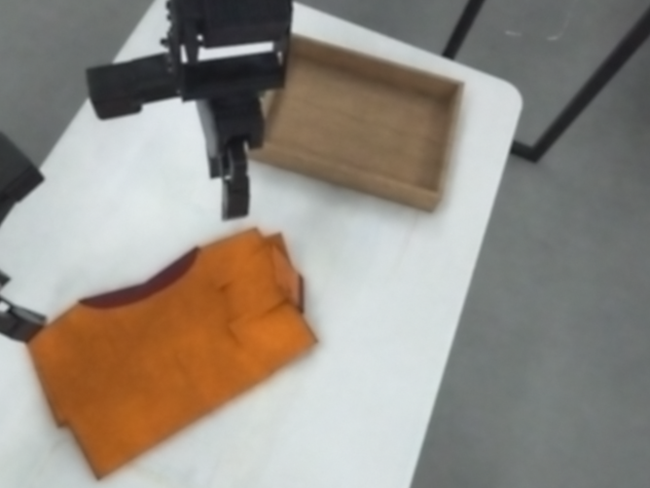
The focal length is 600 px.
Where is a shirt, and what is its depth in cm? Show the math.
Pixel: (126, 340)
Edge pixels: (51, 412), (292, 266)
Span in the image = √((292 − 51)² + (412 − 266)²) = 282 px
Physical span ≈ 32.8 cm
Distance from the camera = focal length × physical span / span in the image = 600 × 32.8 / 282 = 69.8 cm
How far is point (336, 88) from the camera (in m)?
0.91
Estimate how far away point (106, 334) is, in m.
0.72
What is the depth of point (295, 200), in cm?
83.4
